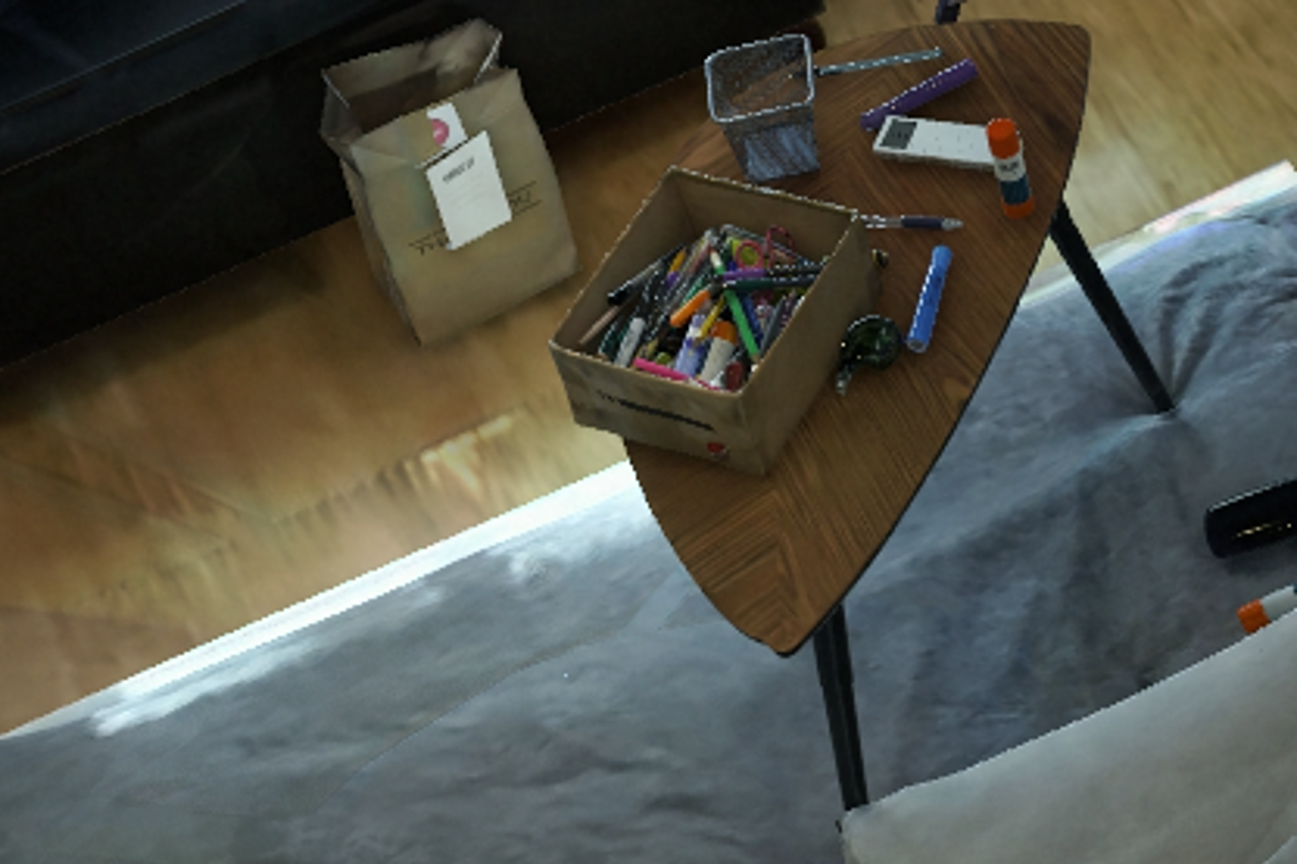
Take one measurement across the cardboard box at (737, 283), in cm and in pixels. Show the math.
Actual size: about 26.3 cm
Edge pixels: (637, 439), (793, 196)
Apparent size = sqrt((793 - 637)^2 + (439 - 196)^2) = 289 px
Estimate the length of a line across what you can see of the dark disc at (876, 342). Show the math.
Actual size: about 6.2 cm
Edge pixels: (838, 362), (900, 331)
Apparent size = sqrt((900 - 838)^2 + (362 - 331)^2) = 69 px
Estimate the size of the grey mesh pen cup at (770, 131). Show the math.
Actual size: about 13.0 cm
Edge pixels: (753, 44), (780, 180)
Apparent size = sqrt((780 - 753)^2 + (180 - 44)^2) = 139 px
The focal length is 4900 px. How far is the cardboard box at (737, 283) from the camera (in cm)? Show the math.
Depth = focal length * actual size / apparent size = 4900 * 26.3 / 289 = 445.9 cm
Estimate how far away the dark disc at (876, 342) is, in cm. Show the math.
Depth = focal length * actual size / apparent size = 4900 * 6.2 / 69 = 440.3 cm
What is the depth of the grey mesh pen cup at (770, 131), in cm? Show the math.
Depth = focal length * actual size / apparent size = 4900 * 13.0 / 139 = 458.3 cm
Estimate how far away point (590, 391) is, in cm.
437.3
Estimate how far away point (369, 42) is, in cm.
579.3
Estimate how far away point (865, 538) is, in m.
4.259
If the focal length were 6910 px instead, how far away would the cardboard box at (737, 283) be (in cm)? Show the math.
Depth = focal length * actual size / apparent size = 6910 * 26.3 / 289 = 628.8 cm
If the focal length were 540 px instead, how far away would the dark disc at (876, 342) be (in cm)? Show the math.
Depth = focal length * actual size / apparent size = 540 * 6.2 / 69 = 48.5 cm
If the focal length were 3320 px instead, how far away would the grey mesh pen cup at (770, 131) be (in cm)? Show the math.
Depth = focal length * actual size / apparent size = 3320 * 13.0 / 139 = 310.5 cm
